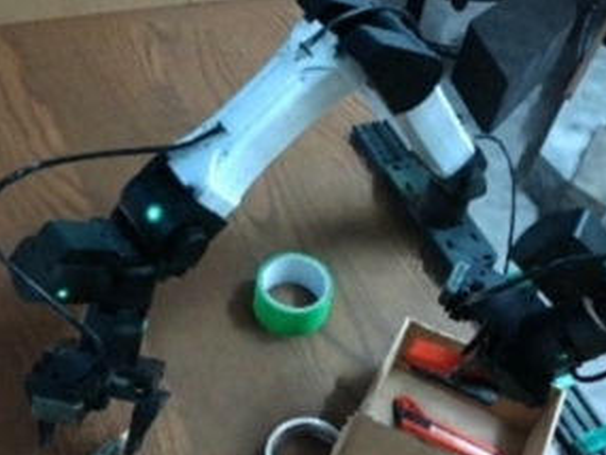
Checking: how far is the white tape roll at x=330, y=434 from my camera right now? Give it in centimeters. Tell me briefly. Depth: 85.3 centimeters.
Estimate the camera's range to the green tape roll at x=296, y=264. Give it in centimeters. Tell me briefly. 98.1 centimeters or so.
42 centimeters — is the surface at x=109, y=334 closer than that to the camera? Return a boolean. False
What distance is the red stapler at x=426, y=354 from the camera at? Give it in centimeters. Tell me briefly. About 77.1 centimeters.
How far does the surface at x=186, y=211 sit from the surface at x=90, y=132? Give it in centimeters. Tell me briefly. About 49.3 centimeters apart.
